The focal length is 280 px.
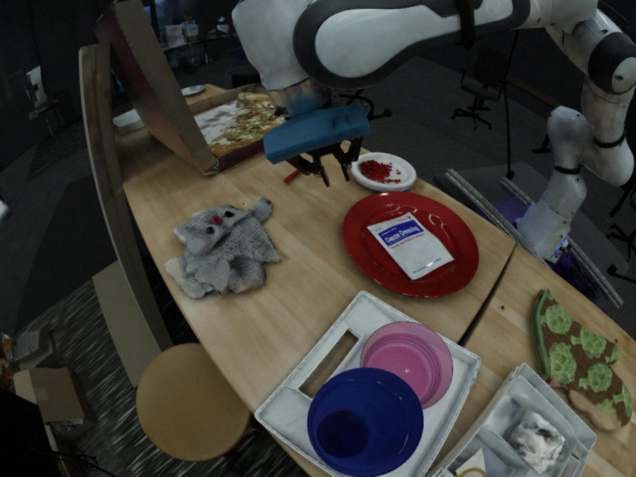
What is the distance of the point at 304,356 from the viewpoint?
0.360 m

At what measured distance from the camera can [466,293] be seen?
431 mm

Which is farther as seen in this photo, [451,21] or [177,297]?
[177,297]

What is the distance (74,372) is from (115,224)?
45.00 inches

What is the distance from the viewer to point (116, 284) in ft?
4.815

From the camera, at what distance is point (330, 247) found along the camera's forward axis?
49.7 cm

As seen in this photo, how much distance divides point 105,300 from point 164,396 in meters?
1.226

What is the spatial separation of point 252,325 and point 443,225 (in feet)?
1.319

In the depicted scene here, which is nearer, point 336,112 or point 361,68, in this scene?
point 361,68

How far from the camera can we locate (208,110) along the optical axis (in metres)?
0.960

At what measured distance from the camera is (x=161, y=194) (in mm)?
597

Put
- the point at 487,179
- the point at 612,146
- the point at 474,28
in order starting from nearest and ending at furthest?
the point at 474,28 < the point at 612,146 < the point at 487,179

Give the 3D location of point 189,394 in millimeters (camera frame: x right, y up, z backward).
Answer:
(-320, -389, -582)

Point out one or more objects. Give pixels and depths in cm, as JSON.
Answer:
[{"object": "cardboard pizza box", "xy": [153, 84], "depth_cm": 40.6}, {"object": "blue cup", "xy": [380, 406], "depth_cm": 24.1}, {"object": "white box", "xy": [552, 407], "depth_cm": 23.5}, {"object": "long flat slab", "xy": [123, 300], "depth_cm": 139.8}]

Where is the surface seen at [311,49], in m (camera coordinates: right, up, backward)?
(-0.006, 0.165, -0.210)

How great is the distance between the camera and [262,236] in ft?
1.638

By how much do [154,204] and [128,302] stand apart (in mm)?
1202

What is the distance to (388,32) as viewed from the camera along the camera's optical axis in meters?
0.194
